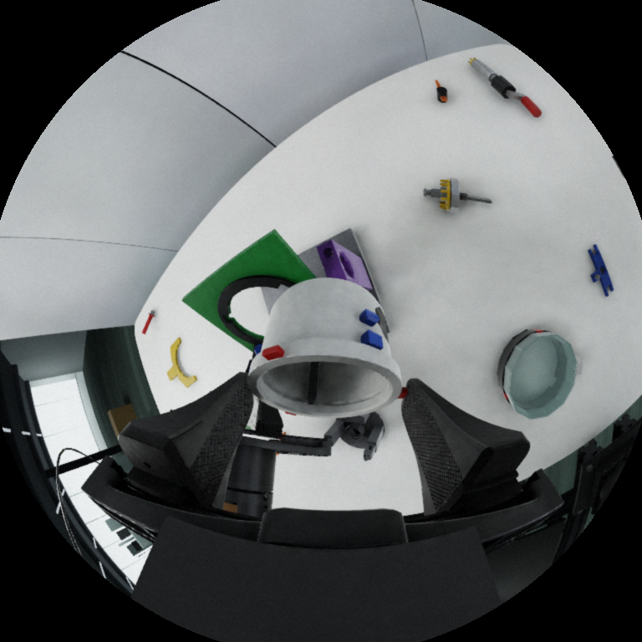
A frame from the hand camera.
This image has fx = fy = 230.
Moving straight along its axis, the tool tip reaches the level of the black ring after 70 mm.
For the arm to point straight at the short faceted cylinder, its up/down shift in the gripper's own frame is 24 mm down.
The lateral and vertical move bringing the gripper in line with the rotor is 118 mm right and 134 mm up.
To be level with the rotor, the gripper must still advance 112 mm.
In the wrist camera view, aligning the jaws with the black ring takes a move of 82 mm left and 37 mm up.
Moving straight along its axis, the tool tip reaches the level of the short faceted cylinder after 22 mm.
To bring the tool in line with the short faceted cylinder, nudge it right.
